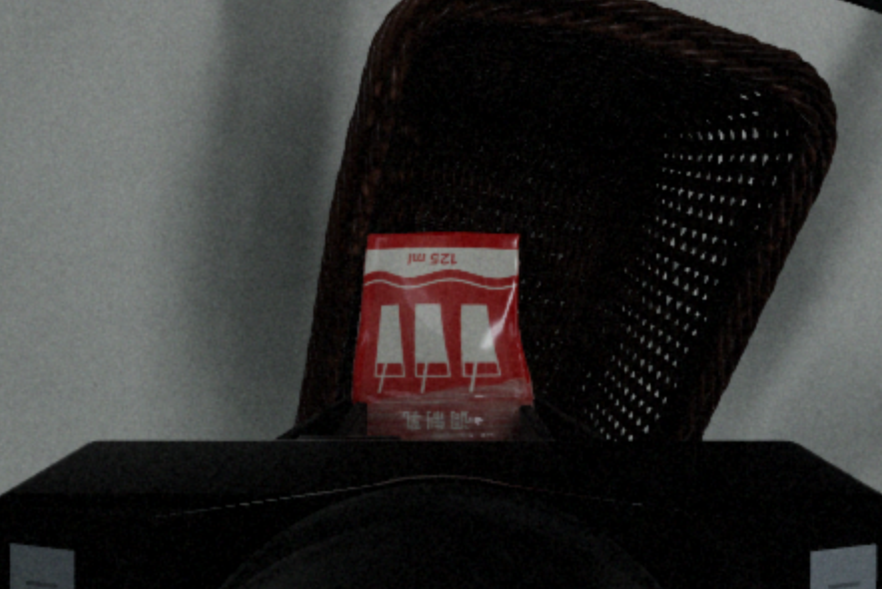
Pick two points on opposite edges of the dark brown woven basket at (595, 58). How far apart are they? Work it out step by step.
Physical span ≈ 19.1 cm
Edges: (335, 188), (784, 262)
Span in the image = √((784 - 335)² + (262 - 188)²) = 455 px
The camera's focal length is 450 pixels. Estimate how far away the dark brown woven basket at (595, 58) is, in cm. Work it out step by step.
Depth = focal length · physical span / span in the image = 450 · 19.1 / 455 = 18.9 cm
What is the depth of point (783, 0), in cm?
26.3
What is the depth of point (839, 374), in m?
0.349
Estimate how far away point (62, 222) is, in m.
0.261
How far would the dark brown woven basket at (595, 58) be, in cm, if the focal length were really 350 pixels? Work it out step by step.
Depth = focal length · physical span / span in the image = 350 · 19.1 / 455 = 14.7 cm
